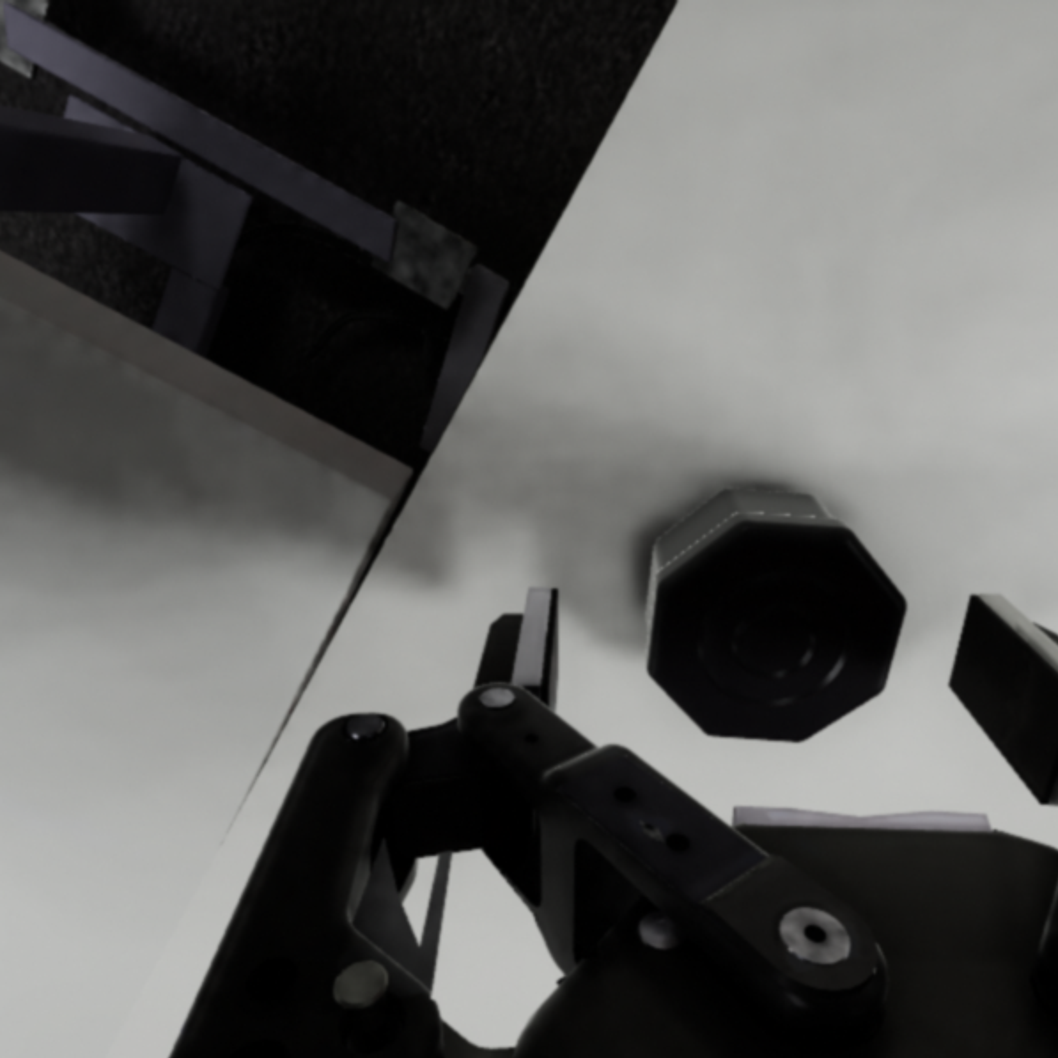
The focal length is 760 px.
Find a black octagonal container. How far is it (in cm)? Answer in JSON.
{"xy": [750, 578], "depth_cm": 15.2}
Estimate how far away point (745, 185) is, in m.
0.15
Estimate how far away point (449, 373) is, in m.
0.86
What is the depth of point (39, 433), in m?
0.17
